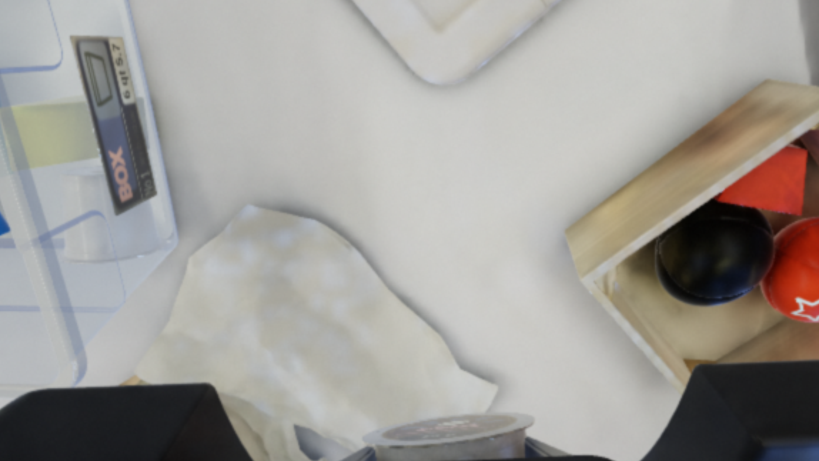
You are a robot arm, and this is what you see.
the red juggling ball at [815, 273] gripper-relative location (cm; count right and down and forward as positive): (18, -1, 9)
